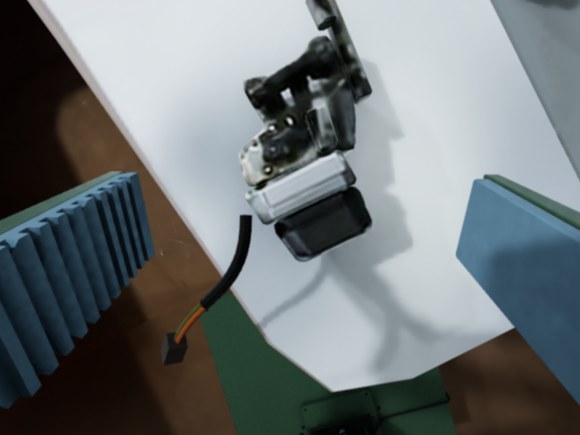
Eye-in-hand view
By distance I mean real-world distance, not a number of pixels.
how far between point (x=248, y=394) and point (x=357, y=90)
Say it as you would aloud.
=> seven hundred ninety-four millimetres
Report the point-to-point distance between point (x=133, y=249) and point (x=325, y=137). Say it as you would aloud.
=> eighty-two millimetres
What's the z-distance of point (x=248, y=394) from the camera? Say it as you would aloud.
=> seven hundred fifty-three millimetres
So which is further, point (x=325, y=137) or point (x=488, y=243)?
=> point (x=325, y=137)
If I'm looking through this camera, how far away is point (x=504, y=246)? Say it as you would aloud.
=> sixty-four millimetres
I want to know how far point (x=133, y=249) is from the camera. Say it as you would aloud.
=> eighty-one millimetres
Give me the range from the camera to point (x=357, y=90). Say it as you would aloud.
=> one hundred thirty-seven millimetres
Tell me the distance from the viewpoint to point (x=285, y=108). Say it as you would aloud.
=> one hundred thirty-nine millimetres
